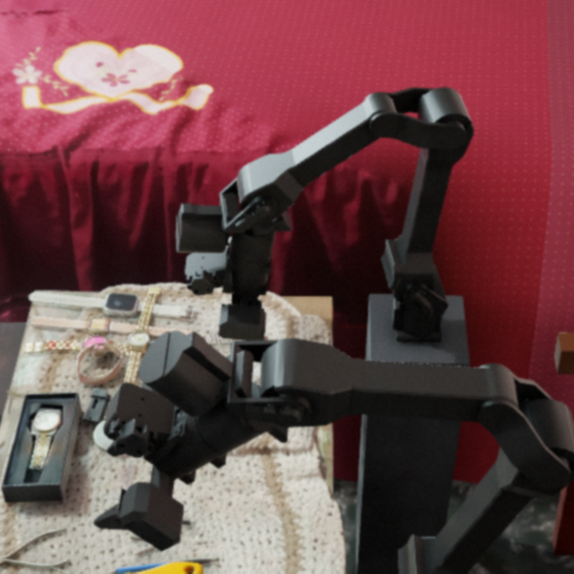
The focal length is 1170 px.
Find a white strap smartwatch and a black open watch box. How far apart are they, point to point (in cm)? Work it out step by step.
White strap smartwatch: at (122, 300), depth ≈ 175.5 cm
Black open watch box: at (41, 489), depth ≈ 148.4 cm
Gap across the image ≈ 24.4 cm
Depth gap = 175.5 - 148.4 = 27.1 cm
Straight-line distance = √(gap across the image² + depth gap²) = √(24.4² + 27.1²) = 36.5 cm
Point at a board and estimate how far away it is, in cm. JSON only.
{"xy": [20, 378], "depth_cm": 166.6}
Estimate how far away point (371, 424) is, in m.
1.767
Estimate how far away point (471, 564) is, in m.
1.218
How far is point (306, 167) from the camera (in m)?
1.474
